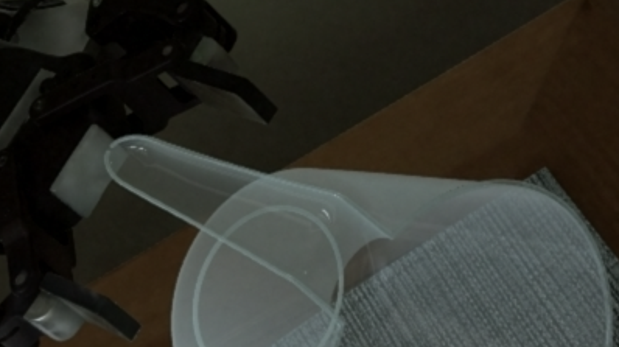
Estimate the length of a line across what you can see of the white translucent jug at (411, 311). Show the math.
True span ≈ 15.7 cm
Endpoints: (175, 283), (612, 336)
Apparent span = √((612 - 175)² + (336 - 283)²) = 440 px
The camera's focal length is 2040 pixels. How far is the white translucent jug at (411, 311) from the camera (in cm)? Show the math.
Depth = focal length · true span / apparent span = 2040 · 15.7 / 440 = 72.8 cm
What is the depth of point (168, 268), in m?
0.91
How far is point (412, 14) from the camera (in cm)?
121.7
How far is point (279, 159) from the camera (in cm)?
126.1
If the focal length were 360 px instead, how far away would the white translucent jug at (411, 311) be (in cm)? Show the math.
Depth = focal length · true span / apparent span = 360 · 15.7 / 440 = 12.8 cm
